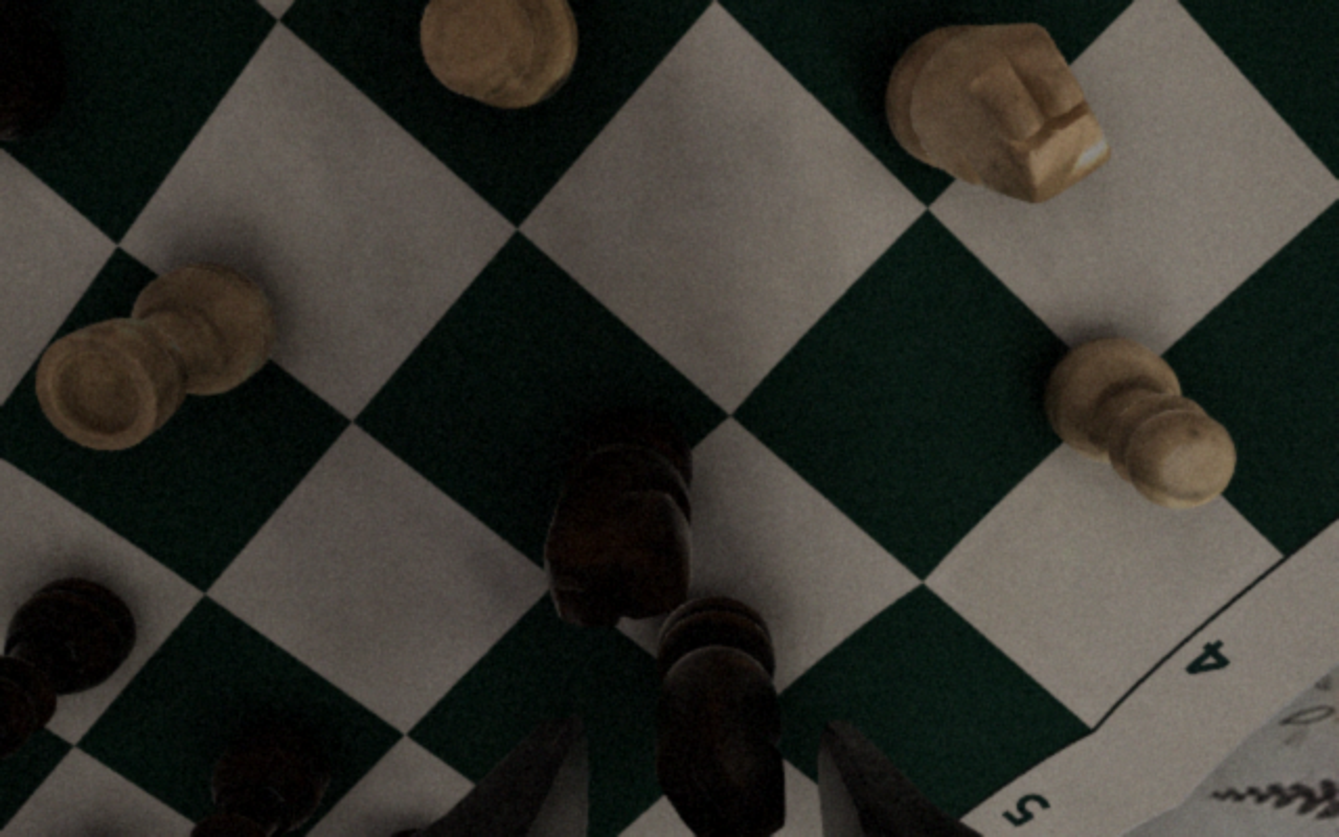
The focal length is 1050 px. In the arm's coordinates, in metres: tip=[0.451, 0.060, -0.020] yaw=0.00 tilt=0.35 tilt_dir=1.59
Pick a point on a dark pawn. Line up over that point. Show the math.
Dark pawn: at (72, 647)
Where the gripper would land: (689, 673)
Offset right in the image ~ -0.087 m
Offset up in the image ~ 0.007 m
Image right, in the arm's axes = (cos(yaw), sin(yaw)) = (cos(0.00), sin(0.00)) = (1.000, 0.000)
Image up, in the arm's axes = (-sin(yaw), cos(yaw)) = (0.000, 1.000)
Move = offset right * image right + offset up * image up = -0.087 * (1.000, 0.000) + 0.007 * (0.000, 1.000) = (-0.087, 0.007) m
Target = tip + move = (0.451, 0.060) + (-0.087, 0.007) = (0.364, 0.067) m
Distance to move = sqrt((-0.087)**2 + 0.007**2) = 0.087 m
Lined up already (within 0.02 m)? 0.087 >= 0.02, so no
